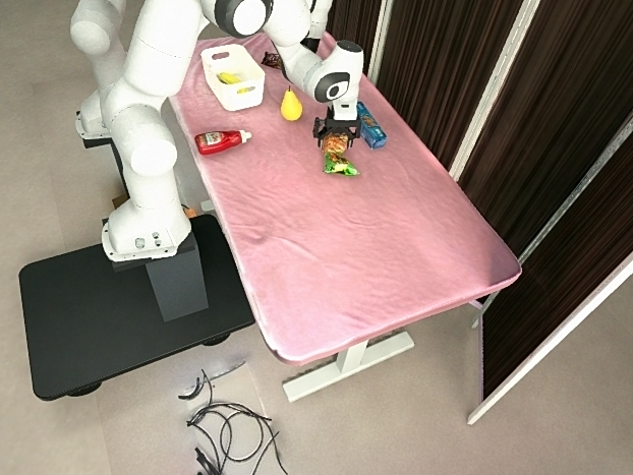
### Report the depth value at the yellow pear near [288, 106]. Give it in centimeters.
156 centimetres

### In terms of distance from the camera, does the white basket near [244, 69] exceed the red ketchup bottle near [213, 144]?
yes

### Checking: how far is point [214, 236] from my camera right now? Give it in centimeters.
197 centimetres

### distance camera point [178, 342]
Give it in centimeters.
165 centimetres

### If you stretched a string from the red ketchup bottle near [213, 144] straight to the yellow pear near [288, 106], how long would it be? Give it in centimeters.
30 centimetres

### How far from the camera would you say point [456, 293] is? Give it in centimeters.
121 centimetres

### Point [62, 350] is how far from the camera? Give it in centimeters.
160 centimetres

